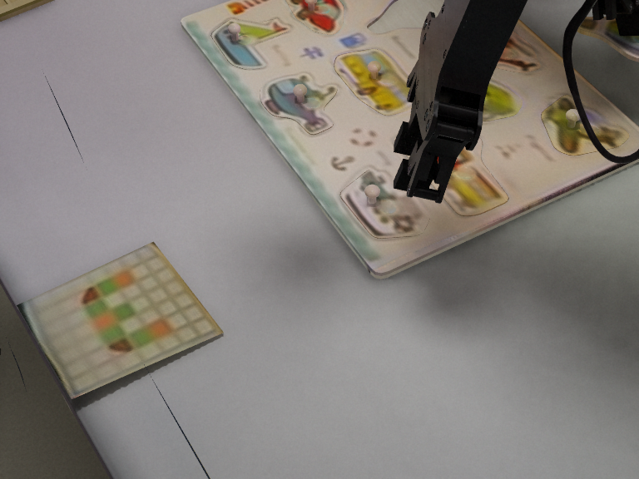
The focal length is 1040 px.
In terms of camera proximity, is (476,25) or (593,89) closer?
(476,25)

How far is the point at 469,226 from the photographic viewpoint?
64.9 centimetres

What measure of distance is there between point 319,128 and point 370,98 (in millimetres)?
46

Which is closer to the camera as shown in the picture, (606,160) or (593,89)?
(606,160)

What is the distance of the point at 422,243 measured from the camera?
642 millimetres

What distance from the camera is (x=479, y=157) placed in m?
0.688

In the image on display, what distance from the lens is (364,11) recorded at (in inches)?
31.27

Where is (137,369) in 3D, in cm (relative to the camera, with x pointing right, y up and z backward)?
(-10.2, -7.3, -58.8)

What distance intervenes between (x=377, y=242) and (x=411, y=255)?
23mm

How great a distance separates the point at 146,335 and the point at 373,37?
30.1 centimetres

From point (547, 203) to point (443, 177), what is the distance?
0.534ft

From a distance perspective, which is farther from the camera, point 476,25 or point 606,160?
point 606,160

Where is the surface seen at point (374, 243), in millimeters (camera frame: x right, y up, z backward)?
(34, -2, -643)

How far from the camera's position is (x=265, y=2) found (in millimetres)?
806

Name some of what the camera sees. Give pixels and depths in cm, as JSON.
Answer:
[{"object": "pattern card", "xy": [127, 297], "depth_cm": 62.7}, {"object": "wooden puzzle board", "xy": [385, 27], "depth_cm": 78.6}]

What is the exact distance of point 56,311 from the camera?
621mm

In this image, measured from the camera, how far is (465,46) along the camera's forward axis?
1.608ft

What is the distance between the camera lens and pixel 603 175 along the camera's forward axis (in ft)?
2.224
